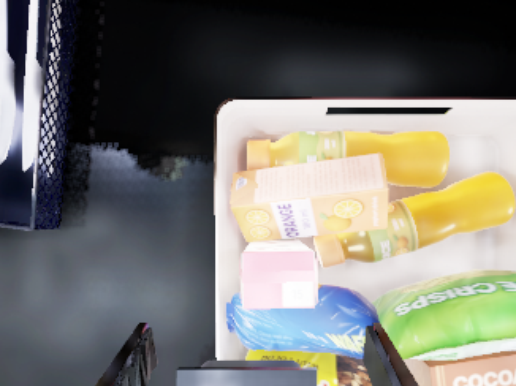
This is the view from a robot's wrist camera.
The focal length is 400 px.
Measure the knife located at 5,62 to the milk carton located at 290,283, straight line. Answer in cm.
33.1
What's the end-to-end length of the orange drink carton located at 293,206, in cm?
11.6
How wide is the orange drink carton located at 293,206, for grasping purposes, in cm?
5.9
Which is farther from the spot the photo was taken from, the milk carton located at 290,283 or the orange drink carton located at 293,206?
orange drink carton
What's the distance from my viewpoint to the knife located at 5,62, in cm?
35.9
